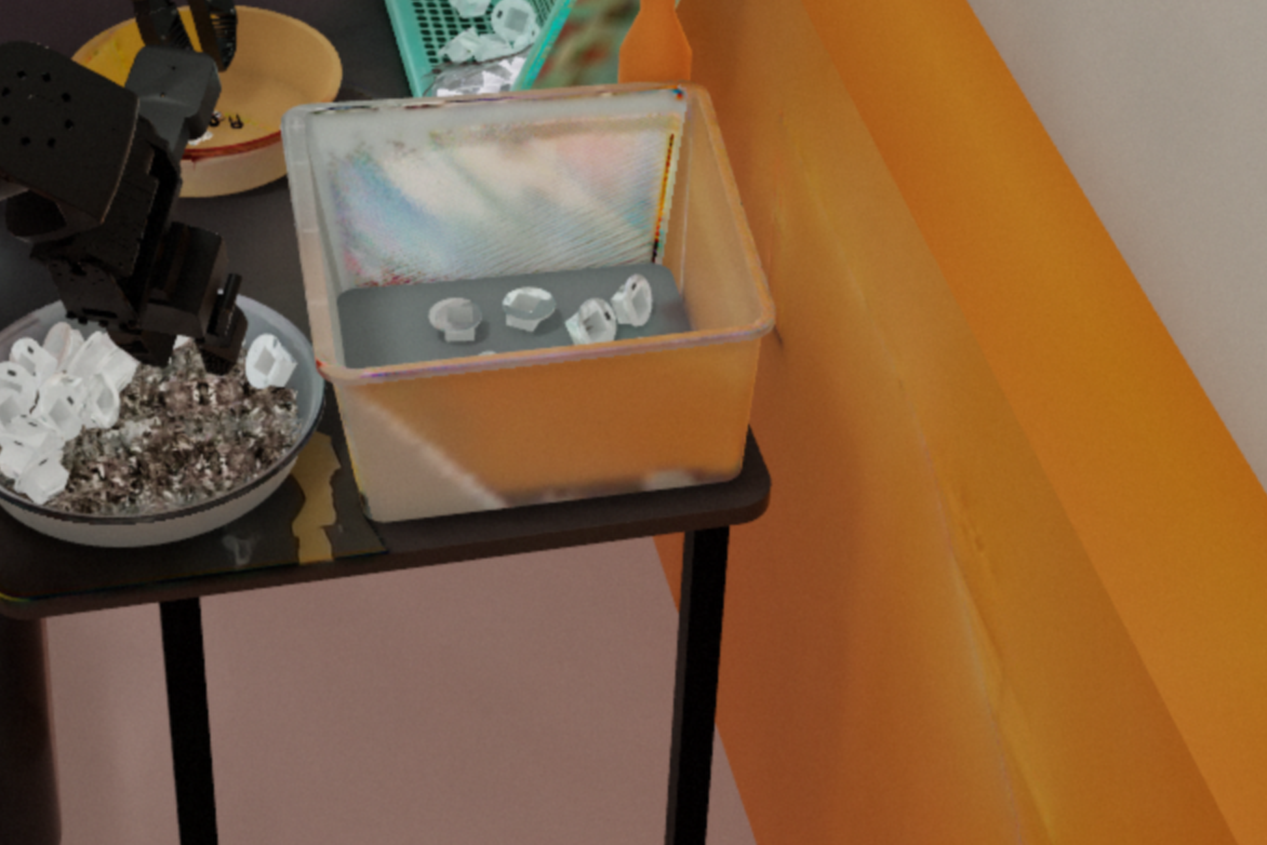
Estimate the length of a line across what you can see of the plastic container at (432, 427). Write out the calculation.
Real span: about 29.1 cm
Edge pixels: (309, 317), (760, 263)
Span in pixels = sqrt((760 - 309)^2 + (317 - 263)^2) = 454 px
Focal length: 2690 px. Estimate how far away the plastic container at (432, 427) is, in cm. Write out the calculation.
Distance from the camera = focal length * real span / span in pixels = 2690 * 29.1 / 454 = 172.4 cm
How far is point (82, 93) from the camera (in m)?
1.438
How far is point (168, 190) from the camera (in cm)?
158.9
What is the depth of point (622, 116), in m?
1.919
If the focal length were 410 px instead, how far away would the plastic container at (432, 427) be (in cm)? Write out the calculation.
Distance from the camera = focal length * real span / span in pixels = 410 * 29.1 / 454 = 26.3 cm
